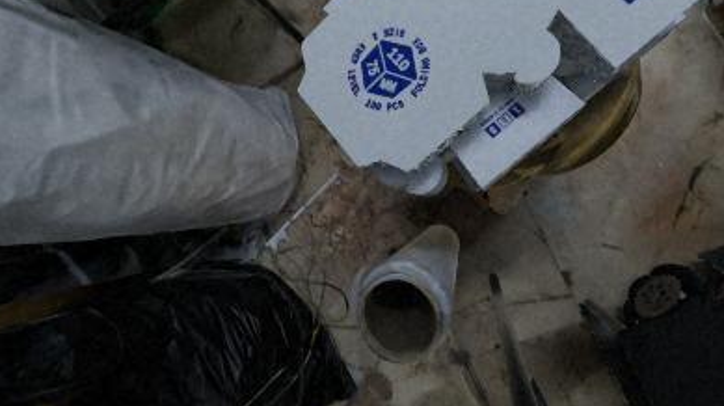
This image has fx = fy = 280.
**With the gripper opened to 20 centimetres, will the hollow cylinder fit between the fingers? Write 1 for yes and 0 for no.**
1

**How far back from the lens is the black trash bag seen at (x=56, y=375)? Tell me briefly.**
The camera is separated from the black trash bag seen at (x=56, y=375) by 40.9 centimetres.

